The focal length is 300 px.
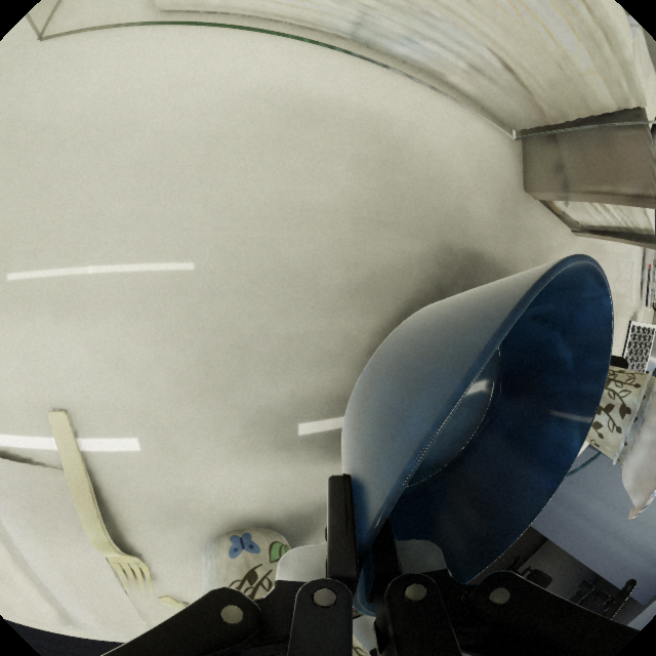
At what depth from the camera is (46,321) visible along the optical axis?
0.087m

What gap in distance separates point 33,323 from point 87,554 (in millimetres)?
151

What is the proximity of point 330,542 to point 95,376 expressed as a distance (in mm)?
113

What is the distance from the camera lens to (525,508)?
139 mm

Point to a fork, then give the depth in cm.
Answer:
(67, 455), 9.6 cm

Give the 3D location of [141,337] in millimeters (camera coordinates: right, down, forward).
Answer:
(-76, 4, 107)

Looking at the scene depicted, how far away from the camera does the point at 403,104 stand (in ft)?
0.417

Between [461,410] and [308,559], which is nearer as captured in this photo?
[308,559]

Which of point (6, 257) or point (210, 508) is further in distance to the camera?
point (210, 508)

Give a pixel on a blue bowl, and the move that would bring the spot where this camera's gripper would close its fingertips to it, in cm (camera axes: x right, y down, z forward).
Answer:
[467,376], offset (1.9, -4.7, -3.5)

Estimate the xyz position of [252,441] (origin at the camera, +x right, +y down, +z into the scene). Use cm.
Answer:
(-3.7, 5.6, 13.9)

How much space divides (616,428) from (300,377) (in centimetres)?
25.1

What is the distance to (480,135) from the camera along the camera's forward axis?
0.153 metres

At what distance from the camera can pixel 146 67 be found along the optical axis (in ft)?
0.250

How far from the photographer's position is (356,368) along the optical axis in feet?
0.501

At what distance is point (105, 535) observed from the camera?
0.333 ft

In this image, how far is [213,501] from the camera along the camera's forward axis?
13.7 cm

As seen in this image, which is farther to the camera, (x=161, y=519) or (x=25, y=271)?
(x=161, y=519)

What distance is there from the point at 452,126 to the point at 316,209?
108 millimetres
